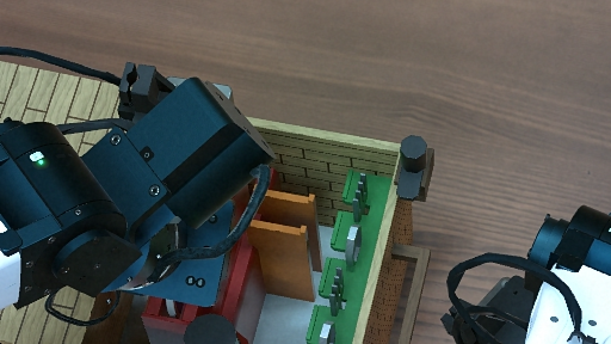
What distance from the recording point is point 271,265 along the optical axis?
51.99 inches

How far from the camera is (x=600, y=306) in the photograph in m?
0.943

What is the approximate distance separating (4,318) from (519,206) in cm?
38.5

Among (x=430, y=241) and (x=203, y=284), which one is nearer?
(x=203, y=284)

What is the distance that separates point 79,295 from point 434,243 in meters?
0.283

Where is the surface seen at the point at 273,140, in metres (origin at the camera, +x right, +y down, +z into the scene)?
(-0.021, -0.021, 1.290)

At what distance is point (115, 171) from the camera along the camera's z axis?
1047 mm

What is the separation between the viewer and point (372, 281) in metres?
1.222

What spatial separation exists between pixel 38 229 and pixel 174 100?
0.114 metres

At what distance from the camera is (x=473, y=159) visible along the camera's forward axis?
1.412 meters

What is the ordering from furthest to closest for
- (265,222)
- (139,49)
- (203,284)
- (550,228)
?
1. (139,49)
2. (265,222)
3. (203,284)
4. (550,228)

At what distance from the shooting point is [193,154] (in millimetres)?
1037

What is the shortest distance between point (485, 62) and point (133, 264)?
465 mm

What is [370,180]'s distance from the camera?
129.8cm

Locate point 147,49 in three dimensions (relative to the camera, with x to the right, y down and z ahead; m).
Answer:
(-0.117, -0.091, 1.472)

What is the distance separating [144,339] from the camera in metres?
1.353

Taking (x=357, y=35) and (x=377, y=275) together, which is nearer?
(x=377, y=275)
